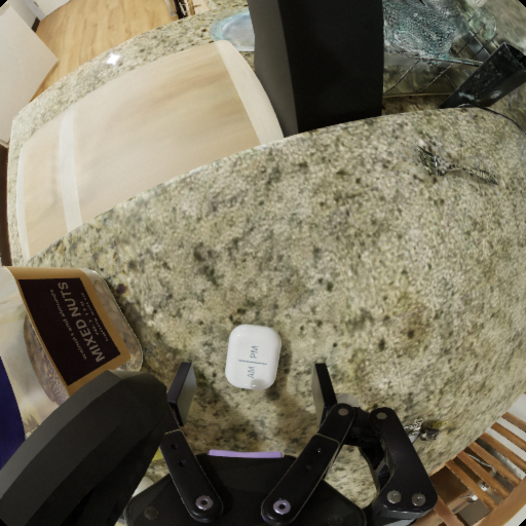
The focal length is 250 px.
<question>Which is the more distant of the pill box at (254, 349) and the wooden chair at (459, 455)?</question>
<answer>The wooden chair.</answer>
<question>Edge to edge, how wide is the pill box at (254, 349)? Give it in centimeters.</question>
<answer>Roughly 4.5 cm.</answer>
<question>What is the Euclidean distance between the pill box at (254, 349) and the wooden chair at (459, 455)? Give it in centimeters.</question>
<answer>Roughly 82.3 cm.</answer>
